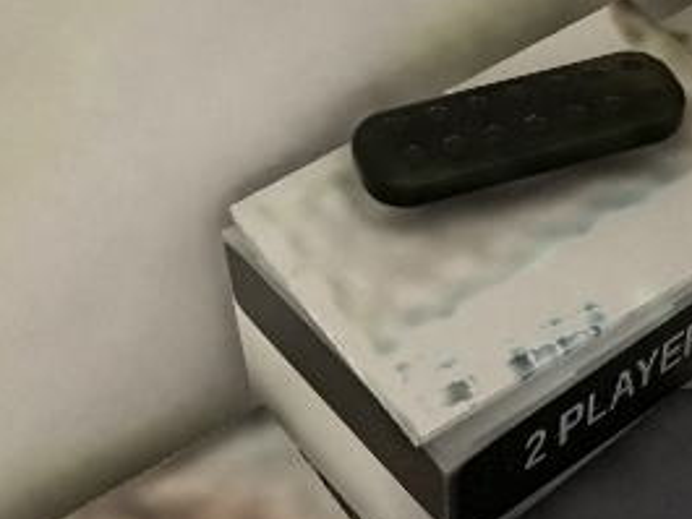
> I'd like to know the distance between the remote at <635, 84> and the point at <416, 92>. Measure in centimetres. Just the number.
8
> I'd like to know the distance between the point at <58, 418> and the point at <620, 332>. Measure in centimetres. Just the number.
20
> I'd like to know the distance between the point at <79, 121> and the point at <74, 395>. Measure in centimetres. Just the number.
11
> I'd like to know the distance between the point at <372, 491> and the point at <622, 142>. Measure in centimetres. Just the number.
14
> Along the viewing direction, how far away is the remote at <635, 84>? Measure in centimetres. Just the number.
53
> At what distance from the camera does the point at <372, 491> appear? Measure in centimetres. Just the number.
52
